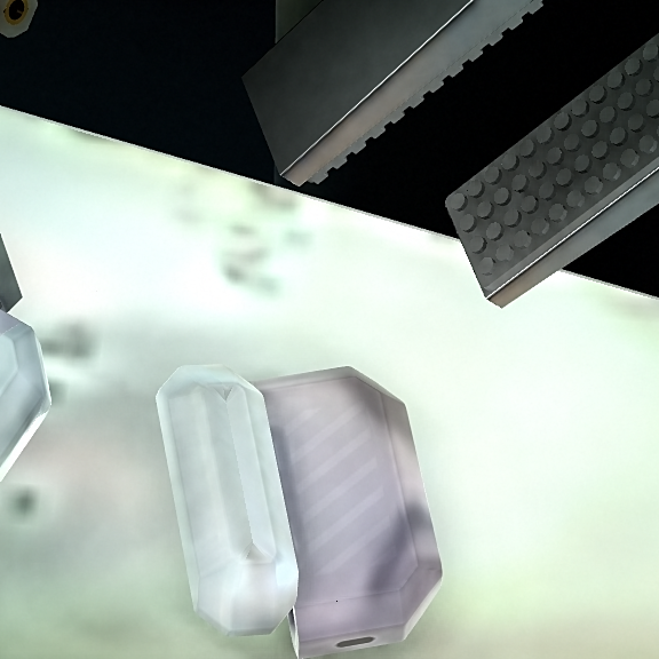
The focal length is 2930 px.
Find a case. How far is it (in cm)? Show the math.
Pixel: (283, 540)
Edge pixels: (279, 376), (329, 654)
Span in the image = sqrt((329 - 279)^2 + (654 - 376)^2) = 282 px
Actual span: about 5.8 cm
Depth = focal length * actual span / span in the image = 2930 * 5.8 / 282 = 60.3 cm
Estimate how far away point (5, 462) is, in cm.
57.4
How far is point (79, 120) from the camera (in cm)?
121.6
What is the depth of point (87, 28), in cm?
123.8
